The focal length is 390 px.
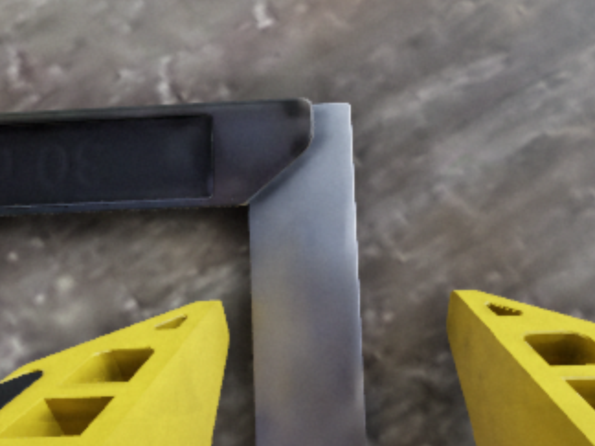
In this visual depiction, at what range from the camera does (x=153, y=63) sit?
0.105 metres

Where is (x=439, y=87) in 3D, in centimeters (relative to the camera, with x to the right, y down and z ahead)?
(3.9, -3.7, 9.7)

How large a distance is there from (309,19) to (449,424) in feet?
0.360

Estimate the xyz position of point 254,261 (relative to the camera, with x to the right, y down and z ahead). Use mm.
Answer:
(-9, 8, 97)

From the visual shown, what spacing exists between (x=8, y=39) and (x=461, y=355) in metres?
0.144

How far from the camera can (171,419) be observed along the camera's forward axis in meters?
0.072

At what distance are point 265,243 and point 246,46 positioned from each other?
54mm

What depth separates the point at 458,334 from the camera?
88mm

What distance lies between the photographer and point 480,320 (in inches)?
2.93

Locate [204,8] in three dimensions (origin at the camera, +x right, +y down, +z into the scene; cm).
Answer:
(-2.5, -6.1, 10.3)

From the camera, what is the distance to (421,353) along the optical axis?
0.099 m

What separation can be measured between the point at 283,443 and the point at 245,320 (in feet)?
0.095

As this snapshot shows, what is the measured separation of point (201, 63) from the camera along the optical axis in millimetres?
104

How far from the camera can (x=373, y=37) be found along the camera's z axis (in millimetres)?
98

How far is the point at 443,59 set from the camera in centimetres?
9.7

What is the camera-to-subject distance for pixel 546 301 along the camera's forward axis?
0.313 ft
